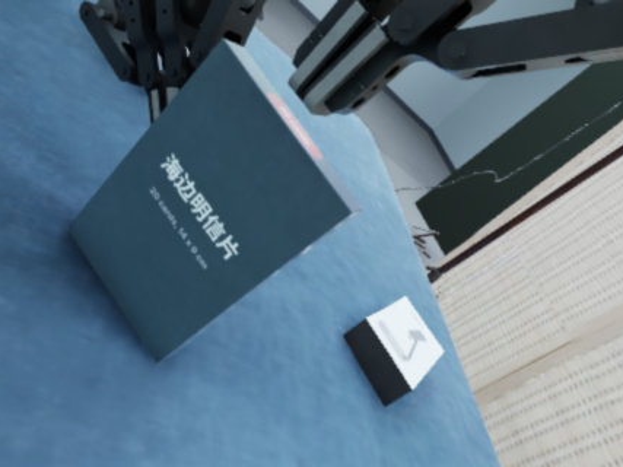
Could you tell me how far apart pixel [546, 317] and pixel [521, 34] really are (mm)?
1157 millimetres
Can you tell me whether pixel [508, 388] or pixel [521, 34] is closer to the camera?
Pixel [521, 34]
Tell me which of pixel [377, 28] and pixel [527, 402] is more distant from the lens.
Pixel [527, 402]
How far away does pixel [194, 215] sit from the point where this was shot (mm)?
225 millimetres
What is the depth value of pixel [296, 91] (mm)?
171 millimetres
